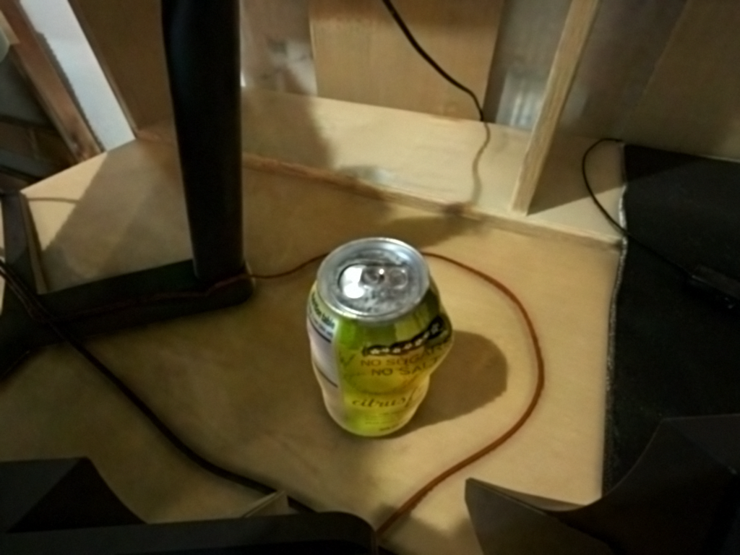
<question>I need to know which of the dark cable @ (x=164, y=429) and the inline switch @ (x=721, y=293) is farther from the camera.</question>
<answer>the inline switch</answer>
<question>I need to know which of the orange cable @ (x=532, y=403) and the yellow soda can @ (x=371, y=295) is farther from the camera.</question>
<answer>the orange cable</answer>
<question>I need to know which of the black cable @ (x=402, y=25) and point (x=496, y=169) is farther from the camera.</question>
<answer>point (x=496, y=169)</answer>
<question>I need to know which of point (x=353, y=76) and point (x=198, y=363) is farther from the camera.</question>
<answer>point (x=353, y=76)</answer>
<question>I need to know which of point (x=651, y=82) and point (x=42, y=335) is farther from the camera.</question>
<answer>point (x=651, y=82)</answer>
<question>What's the depth of point (x=420, y=122) in this frame?</question>
<answer>about 557 mm</answer>
<question>Point (x=634, y=50) is how far from the camera?</question>
<answer>about 451 mm</answer>
<question>distance the orange cable @ (x=532, y=403) and the dark cable @ (x=164, y=429)</question>
<answer>about 247 mm</answer>
